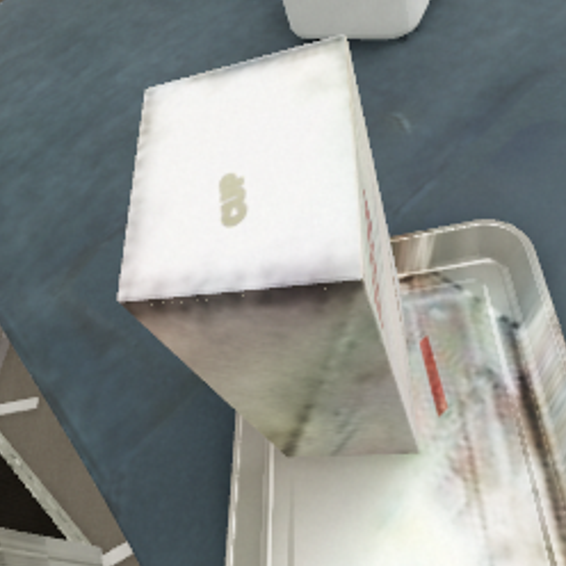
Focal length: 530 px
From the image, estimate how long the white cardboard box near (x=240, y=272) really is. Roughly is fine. 20 centimeters.
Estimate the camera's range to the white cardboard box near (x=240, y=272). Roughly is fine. 16 centimeters.
